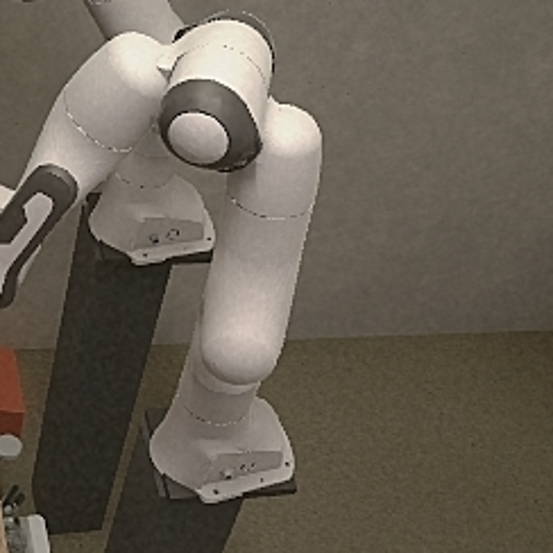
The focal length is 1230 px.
**Question:** Guess how far point <12, 155> is from the lens. (in feet)
**Answer:** approx. 9 feet

**Question:** Guess how far point <443, 132> is from the lens. (in feet)
**Answer:** approx. 10 feet

**Question:** Now find how far point <443, 132> is from point <234, 232>. (in feet)
**Answer:** approx. 5 feet

**Question:** Between point <522, 162> and point <234, 232>, which is nearer the lens?
**Answer:** point <234, 232>

**Question:** Depth reading at point <424, 159> (feet)?
**Answer:** approx. 10 feet

**Question:** So how far is point <424, 159> from point <12, 155> (feet)?
**Answer:** approx. 3 feet

